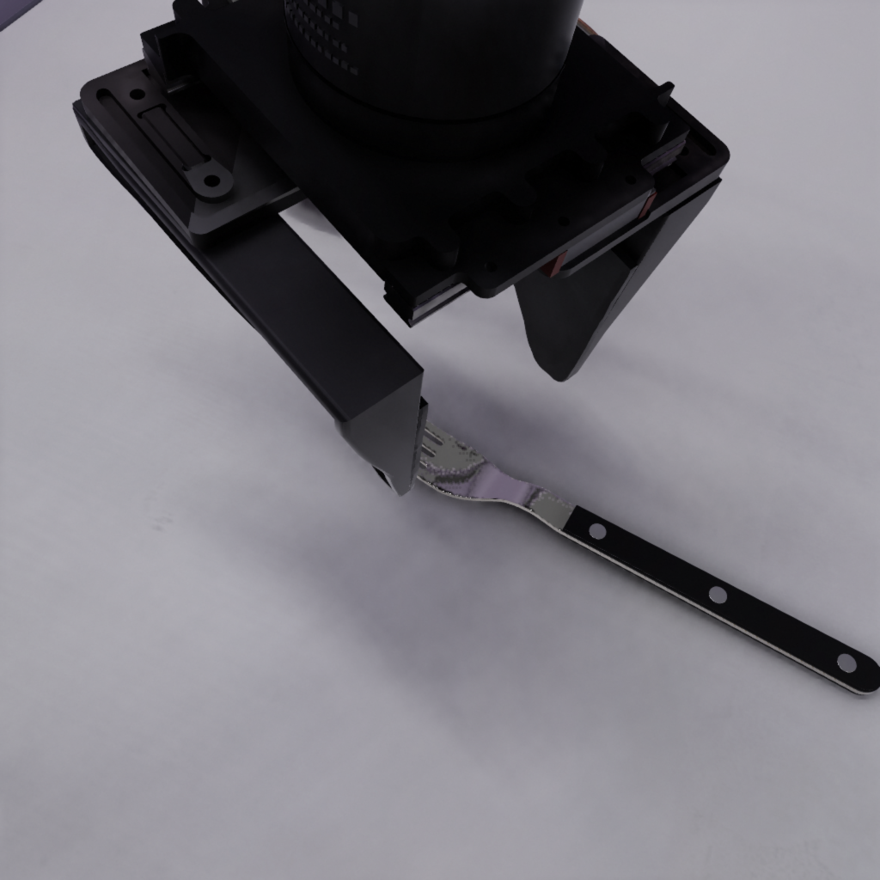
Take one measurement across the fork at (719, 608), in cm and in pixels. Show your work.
Physical span ≈ 17.4 cm
Edges: (434, 456), (874, 691)
Span in pixels = √((874 − 434)² + (691 − 456)²) = 499 px
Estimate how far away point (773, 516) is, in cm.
30.0
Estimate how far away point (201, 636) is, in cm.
27.4
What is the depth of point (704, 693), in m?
0.264
